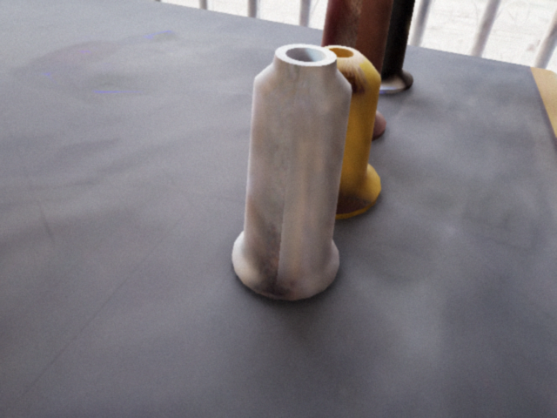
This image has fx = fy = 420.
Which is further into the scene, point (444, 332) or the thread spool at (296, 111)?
point (444, 332)
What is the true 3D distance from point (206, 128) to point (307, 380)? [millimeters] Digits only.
229
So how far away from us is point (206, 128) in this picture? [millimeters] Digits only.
348
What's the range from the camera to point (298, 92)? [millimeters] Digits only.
156
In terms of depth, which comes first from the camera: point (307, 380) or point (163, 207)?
point (307, 380)
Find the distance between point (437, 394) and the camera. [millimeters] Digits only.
182
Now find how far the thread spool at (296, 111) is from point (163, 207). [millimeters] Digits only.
140
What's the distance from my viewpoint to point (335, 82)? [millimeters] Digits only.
161
